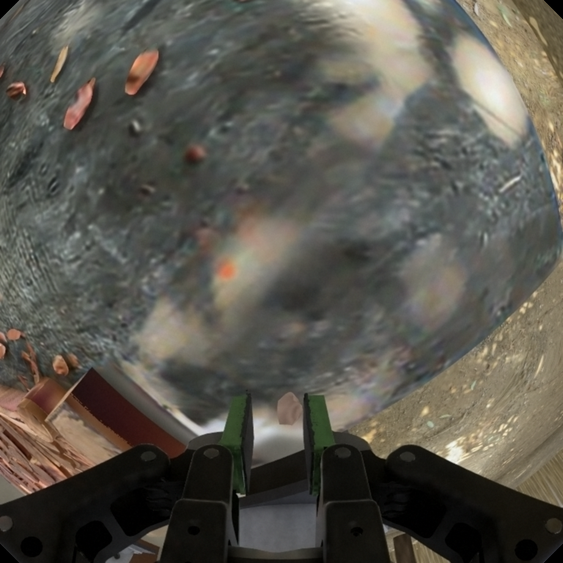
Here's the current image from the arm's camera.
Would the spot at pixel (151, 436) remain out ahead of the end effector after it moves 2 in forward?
No
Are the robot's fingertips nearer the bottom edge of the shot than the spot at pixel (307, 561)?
No
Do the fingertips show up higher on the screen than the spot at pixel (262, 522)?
Yes
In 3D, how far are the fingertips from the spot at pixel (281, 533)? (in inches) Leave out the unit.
6.5
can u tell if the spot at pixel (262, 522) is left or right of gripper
left
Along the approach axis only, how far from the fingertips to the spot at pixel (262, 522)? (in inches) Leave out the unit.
1.9
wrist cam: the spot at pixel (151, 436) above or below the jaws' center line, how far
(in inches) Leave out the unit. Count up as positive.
-1.8
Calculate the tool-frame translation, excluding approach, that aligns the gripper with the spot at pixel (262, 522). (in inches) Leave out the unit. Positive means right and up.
[-0.6, -6.4]
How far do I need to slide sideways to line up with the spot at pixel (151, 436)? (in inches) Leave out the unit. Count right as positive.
-3.4
